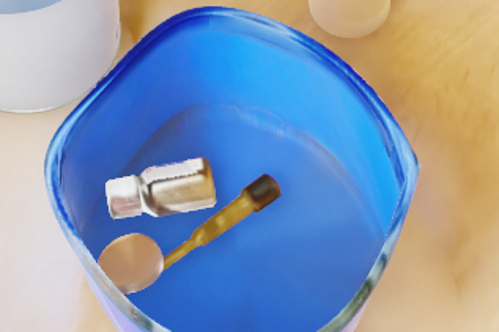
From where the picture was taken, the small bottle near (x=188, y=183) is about 1.5 m away.
